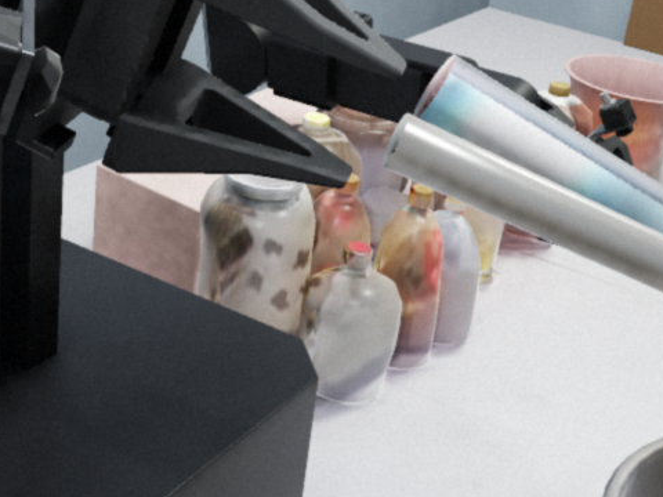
**Question:** How much is the distance from pixel column 43, row 122 to the red-capped container located at column 363, row 327, in cm? Leave out the unit.
**Answer:** 144

**Question:** What's the depth of the red-capped container located at column 363, row 327 in this frame, in cm? Leave out the unit.
**Answer:** 182

**Question:** How far back from the lens is pixel column 194, row 305, in cm? Leave out the unit.
**Answer:** 159

**Question:** Measured from the camera, is pixel column 155, row 28 farther than pixel column 357, row 290? Return a boolean.
**Answer:** false

**Question:** Need to know if pixel column 43, row 122 is further from the camera than pixel column 433, row 434. Return a boolean.
**Answer:** false

**Question:** What depth would a depth sensor at the camera report for pixel column 410, row 320, in cm? Leave out the unit.
**Answer:** 196

**Question:** quick q: pixel column 445, row 341 under 500 cm from the cam? Return a boolean.
**Answer:** true

